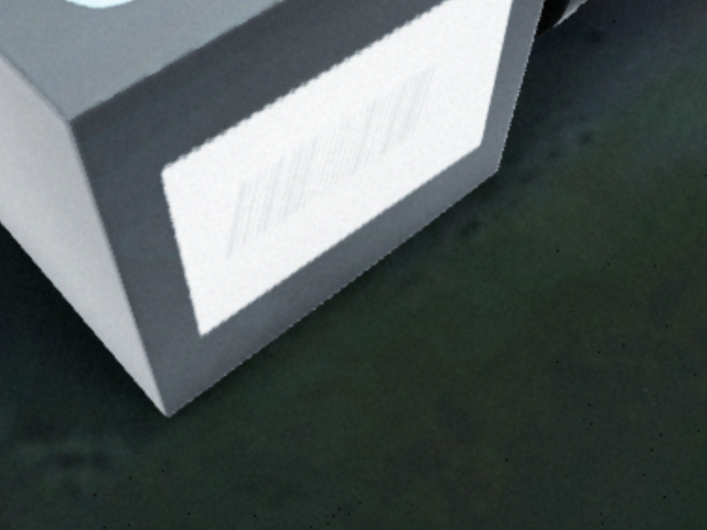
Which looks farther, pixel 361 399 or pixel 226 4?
pixel 361 399

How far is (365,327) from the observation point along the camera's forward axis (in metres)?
0.19

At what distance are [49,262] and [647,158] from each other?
0.14 m

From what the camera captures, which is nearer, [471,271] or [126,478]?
[126,478]

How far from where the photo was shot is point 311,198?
0.514 feet

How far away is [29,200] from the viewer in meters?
0.15

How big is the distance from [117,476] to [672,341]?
11.9 centimetres

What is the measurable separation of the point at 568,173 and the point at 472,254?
3.6 centimetres

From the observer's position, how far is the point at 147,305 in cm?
14.1

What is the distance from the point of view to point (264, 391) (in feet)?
0.59

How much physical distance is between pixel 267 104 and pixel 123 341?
0.192 feet

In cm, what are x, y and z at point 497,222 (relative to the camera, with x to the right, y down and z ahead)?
(3.4, -1.0, 20.6)

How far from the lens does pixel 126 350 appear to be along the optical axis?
0.16 meters

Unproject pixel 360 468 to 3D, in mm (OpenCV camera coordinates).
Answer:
(1, 40, 170)

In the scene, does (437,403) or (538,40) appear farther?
(538,40)

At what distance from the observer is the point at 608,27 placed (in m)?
0.25

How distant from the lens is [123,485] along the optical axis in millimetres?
166
